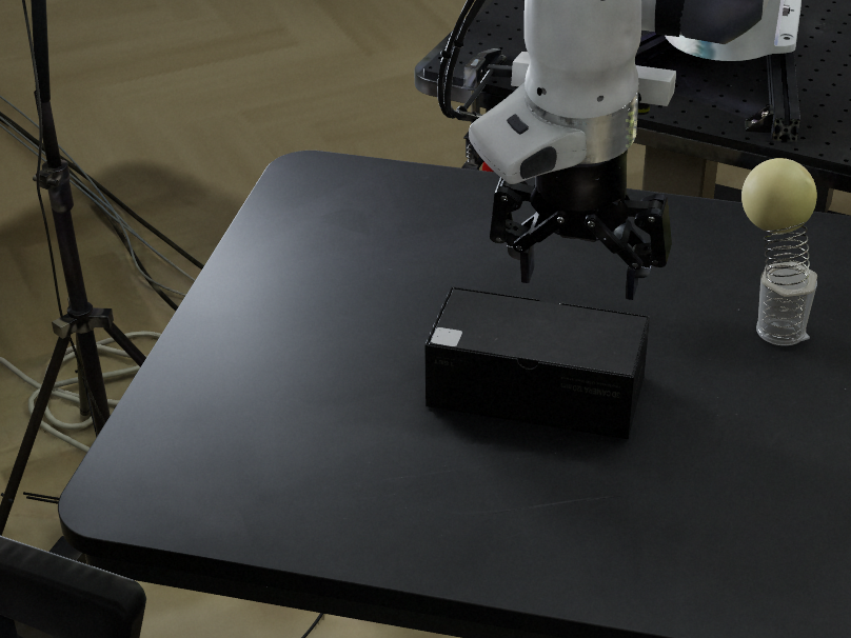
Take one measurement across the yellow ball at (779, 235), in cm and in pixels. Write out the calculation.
Physical size ≈ 19.4 cm
Opposite edges: (779, 158), (779, 345)
Size in pixels = 345 - 158 = 187 px
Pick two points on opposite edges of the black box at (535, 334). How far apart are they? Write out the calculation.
Physical size ≈ 19.4 cm
Opposite edges: (439, 320), (639, 350)
Size in pixels = sqrt((639 - 439)^2 + (350 - 320)^2) = 202 px
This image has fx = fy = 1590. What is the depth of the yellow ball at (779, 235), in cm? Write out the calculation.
Distance = focal length * physical size / size in pixels = 1590 * 19.4 / 187 = 165.0 cm
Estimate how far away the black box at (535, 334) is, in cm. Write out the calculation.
Distance = focal length * physical size / size in pixels = 1590 * 19.4 / 202 = 152.7 cm
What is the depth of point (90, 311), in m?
2.220
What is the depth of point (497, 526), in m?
1.417
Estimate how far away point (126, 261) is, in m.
3.044
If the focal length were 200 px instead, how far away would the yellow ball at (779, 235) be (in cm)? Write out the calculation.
Distance = focal length * physical size / size in pixels = 200 * 19.4 / 187 = 20.7 cm
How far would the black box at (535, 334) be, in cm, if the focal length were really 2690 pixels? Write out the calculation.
Distance = focal length * physical size / size in pixels = 2690 * 19.4 / 202 = 258.3 cm
